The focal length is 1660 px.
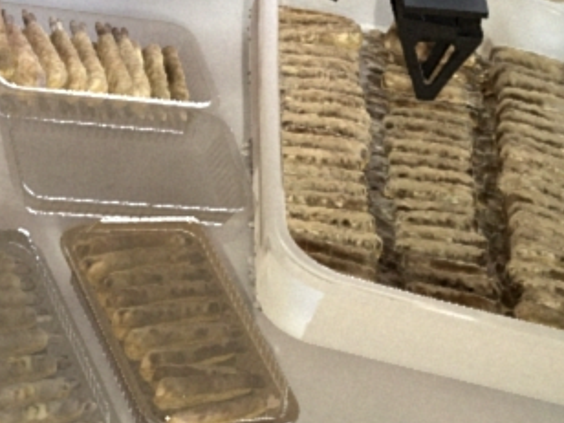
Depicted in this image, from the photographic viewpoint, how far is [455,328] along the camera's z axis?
1.129 metres

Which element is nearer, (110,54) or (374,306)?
(374,306)

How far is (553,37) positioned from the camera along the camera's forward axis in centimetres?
148.8

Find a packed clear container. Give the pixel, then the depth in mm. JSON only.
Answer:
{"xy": [182, 284], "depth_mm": 1058}

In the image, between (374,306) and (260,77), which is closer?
(374,306)

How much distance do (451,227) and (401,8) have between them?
0.609 feet

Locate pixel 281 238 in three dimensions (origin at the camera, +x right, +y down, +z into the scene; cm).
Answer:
(-0.1, 1.8, 110.0)

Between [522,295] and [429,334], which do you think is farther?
[522,295]

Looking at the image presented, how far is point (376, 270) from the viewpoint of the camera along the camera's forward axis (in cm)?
123.3

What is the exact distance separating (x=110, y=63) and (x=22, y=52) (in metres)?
0.069

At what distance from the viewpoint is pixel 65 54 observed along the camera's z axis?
4.056 ft

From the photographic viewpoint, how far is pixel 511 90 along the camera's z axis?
141.2cm

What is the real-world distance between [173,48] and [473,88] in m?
0.275

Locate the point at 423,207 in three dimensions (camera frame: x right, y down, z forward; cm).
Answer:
(10.9, -0.3, 128.6)

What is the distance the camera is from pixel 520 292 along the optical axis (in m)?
1.221

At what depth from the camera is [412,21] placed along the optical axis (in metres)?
1.314

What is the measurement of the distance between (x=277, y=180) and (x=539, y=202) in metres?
0.252

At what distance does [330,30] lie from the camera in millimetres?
1403
